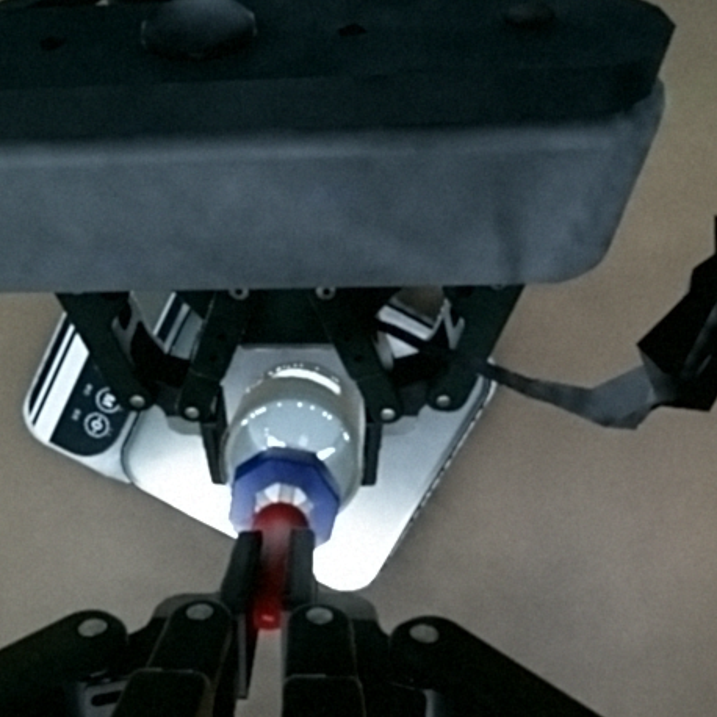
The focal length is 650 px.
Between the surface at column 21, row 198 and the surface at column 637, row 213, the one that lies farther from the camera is the surface at column 637, row 213.
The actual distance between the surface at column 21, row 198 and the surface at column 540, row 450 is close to 30.2 cm.
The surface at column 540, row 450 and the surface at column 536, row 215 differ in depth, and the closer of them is the surface at column 536, row 215.
